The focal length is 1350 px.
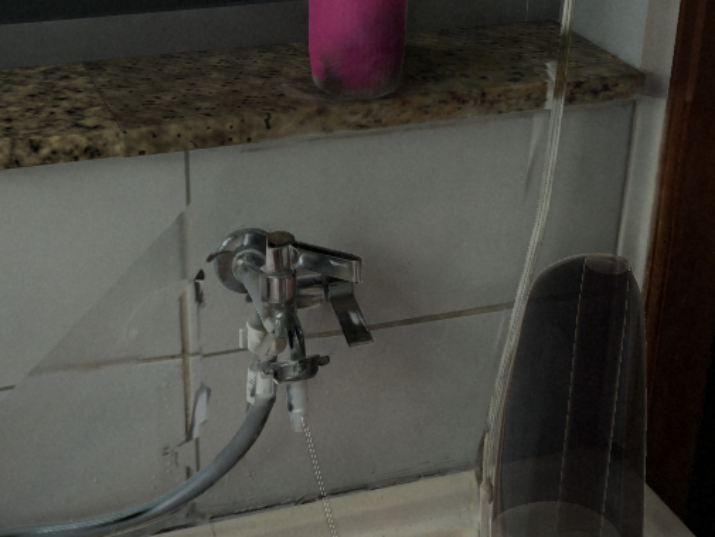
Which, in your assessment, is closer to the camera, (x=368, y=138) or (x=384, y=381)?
(x=368, y=138)

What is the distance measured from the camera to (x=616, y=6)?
3.290ft

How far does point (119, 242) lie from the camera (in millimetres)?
899

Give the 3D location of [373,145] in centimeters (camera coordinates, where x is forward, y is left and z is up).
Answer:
(93.5, -1.1, 8.6)

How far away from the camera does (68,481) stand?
38.07 inches

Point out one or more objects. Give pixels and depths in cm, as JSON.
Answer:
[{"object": "smoky dust cup", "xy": [599, 387], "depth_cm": 90.2}, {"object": "grey hose", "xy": [268, 390], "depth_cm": 93.0}, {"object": "chrome tap", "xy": [235, 274], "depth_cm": 92.8}]

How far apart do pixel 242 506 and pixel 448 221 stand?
271 millimetres

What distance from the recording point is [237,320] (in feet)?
3.145

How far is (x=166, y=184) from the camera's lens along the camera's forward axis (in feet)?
2.929

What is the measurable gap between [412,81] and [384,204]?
0.089 meters

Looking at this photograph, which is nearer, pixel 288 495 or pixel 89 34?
pixel 89 34

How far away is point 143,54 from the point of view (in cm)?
97.5

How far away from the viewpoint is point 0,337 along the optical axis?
899 mm

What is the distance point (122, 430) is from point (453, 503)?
0.904ft

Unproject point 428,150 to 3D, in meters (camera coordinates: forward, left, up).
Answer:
(0.953, -0.050, 0.083)

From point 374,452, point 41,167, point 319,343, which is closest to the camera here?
point 41,167

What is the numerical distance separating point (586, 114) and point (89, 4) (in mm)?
368

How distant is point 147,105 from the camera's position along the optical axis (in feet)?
2.908
